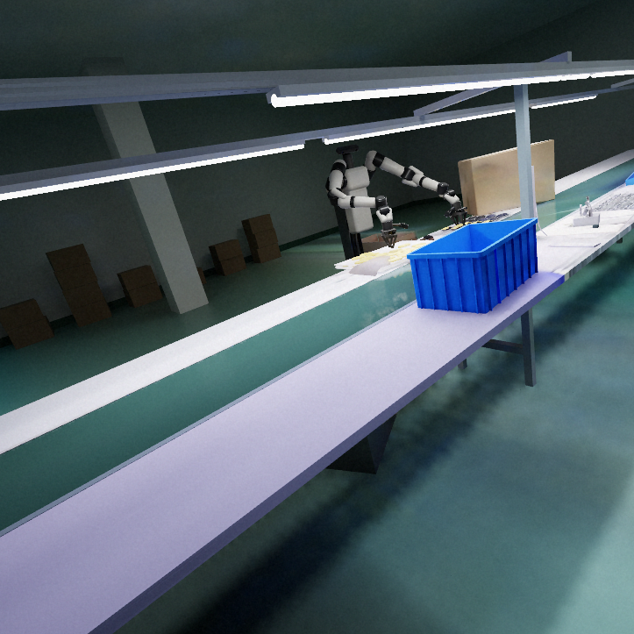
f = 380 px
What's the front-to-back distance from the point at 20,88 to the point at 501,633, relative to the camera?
53.1 cm
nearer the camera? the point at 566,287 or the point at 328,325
the point at 328,325
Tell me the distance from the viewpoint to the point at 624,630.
96.9 cm
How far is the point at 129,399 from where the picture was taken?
115.7 cm
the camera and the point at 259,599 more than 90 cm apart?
yes
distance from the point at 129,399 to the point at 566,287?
334.5 cm
